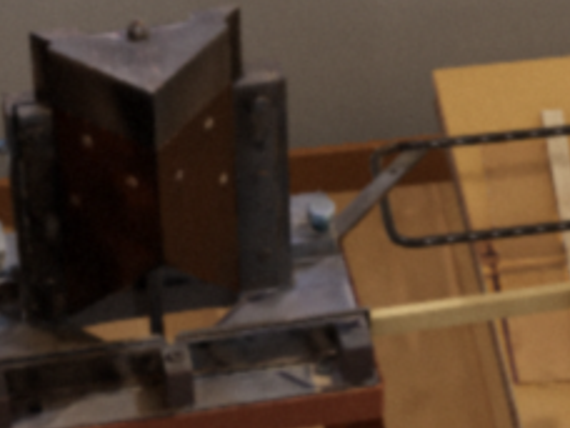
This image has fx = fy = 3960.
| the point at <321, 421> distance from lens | 3.30 m |
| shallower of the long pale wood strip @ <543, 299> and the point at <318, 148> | the long pale wood strip @ <543, 299> |
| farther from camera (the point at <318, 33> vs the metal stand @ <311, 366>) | the point at <318, 33> |
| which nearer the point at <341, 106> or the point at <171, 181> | the point at <171, 181> |
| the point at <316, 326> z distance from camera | 3.30 m |
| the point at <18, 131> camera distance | 3.24 m |
